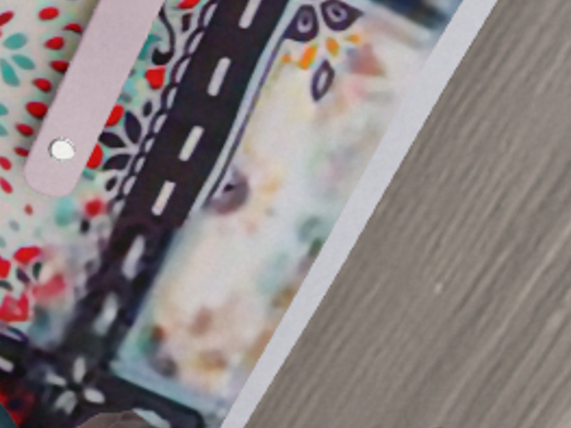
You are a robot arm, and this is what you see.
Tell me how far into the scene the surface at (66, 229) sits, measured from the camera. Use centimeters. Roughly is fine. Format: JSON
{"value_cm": 32}

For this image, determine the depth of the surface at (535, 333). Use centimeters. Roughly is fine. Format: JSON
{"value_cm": 33}

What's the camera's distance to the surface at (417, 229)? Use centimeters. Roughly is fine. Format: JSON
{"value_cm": 32}

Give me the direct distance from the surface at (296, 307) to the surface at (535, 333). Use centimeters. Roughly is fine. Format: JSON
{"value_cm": 6}

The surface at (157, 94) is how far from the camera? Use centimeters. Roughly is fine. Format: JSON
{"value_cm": 31}

